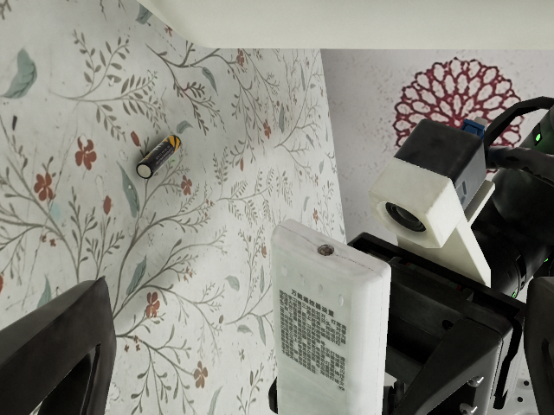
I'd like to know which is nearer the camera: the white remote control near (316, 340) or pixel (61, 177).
the white remote control near (316, 340)

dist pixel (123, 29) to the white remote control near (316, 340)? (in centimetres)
about 21.4 centimetres

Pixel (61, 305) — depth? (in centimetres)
about 10.1 centimetres

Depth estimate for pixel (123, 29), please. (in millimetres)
about 344 millimetres

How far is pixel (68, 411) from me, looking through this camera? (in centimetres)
about 10.4 centimetres

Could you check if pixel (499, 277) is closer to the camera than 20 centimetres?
no

